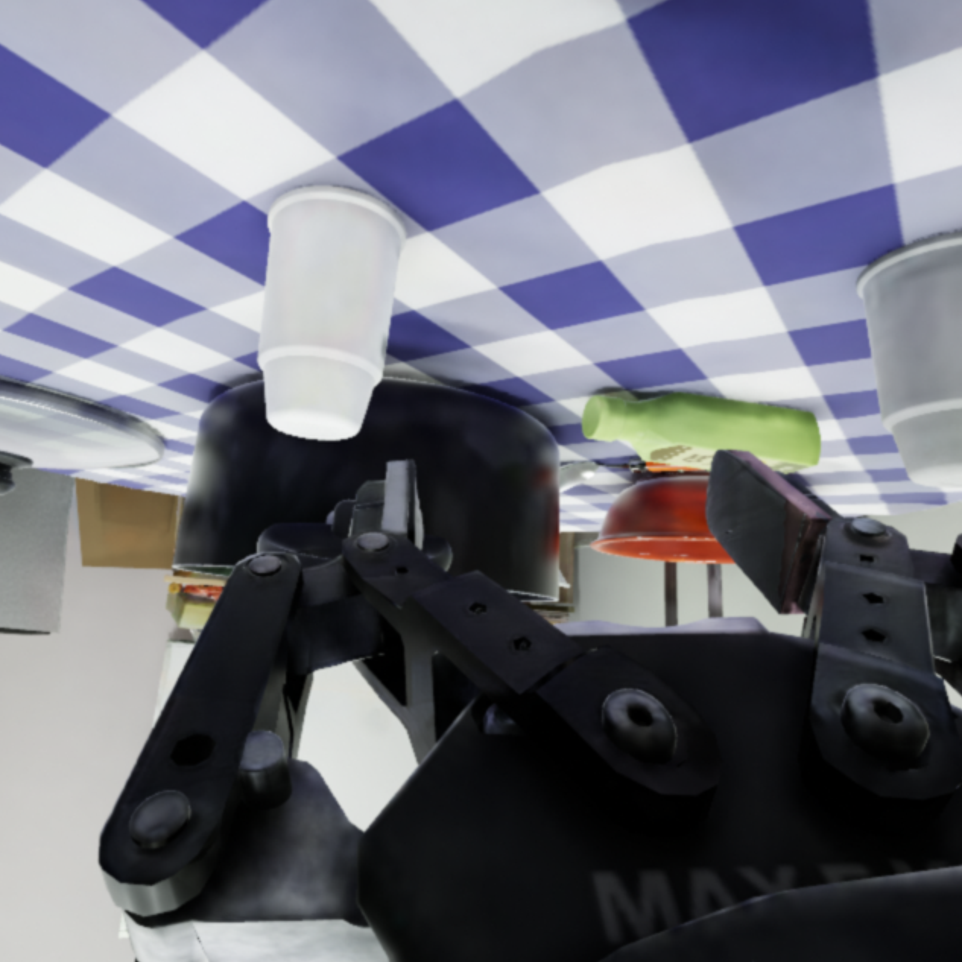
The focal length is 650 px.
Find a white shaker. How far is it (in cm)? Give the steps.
Location: (348, 260)
Edge pixels: (321, 438), (339, 187)
Span in pixels = sqrt((339 - 321)**2 + (438 - 187)**2) = 252 px
Actual span ~ 7.6 cm
Distance = focal length * actual span / span in pixels = 650 * 7.6 / 252 = 19.6 cm
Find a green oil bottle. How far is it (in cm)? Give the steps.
Location: (607, 418)
Edge pixels: (582, 415), (820, 448)
Span in pixels = sqrt((820 - 582)**2 + (448 - 415)**2) = 240 px
Actual span ~ 12.4 cm
Distance = focal length * actual span / span in pixels = 650 * 12.4 / 240 = 33.6 cm
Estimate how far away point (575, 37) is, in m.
0.140
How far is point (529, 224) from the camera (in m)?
0.208
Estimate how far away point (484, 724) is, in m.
0.082
